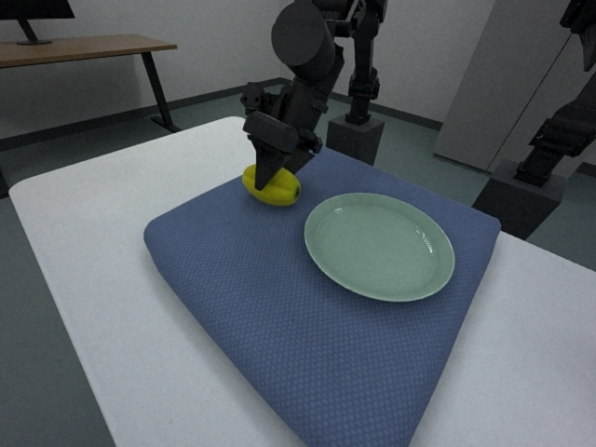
Does the green plate at (339, 237) fit in 6 in of space side to side? Return a boolean.
false
From the camera, how far is the green plate at (339, 237)?
14.3 in
